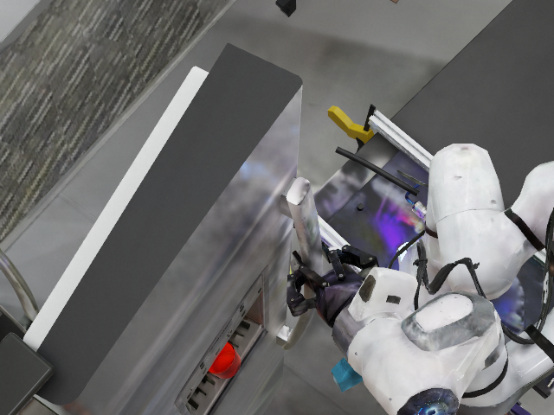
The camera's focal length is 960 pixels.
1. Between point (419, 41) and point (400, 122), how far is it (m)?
1.11
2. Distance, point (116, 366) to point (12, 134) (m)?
2.10
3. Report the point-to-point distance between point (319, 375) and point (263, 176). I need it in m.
1.67
